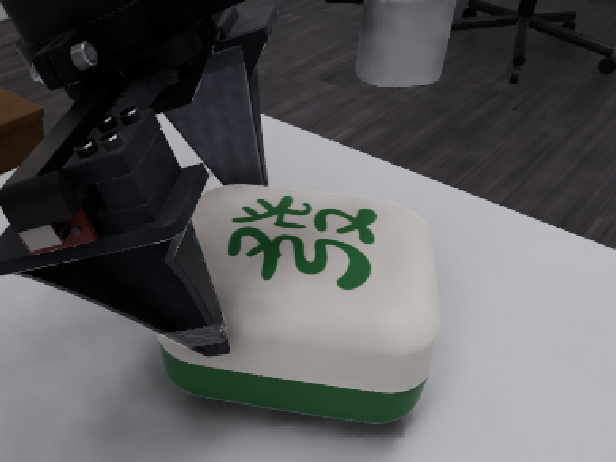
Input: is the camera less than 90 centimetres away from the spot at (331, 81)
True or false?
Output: false
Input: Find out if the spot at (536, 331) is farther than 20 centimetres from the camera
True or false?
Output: true
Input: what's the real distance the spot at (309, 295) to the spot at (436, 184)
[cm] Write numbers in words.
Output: twenty centimetres
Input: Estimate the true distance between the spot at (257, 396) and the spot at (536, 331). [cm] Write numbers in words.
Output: fourteen centimetres
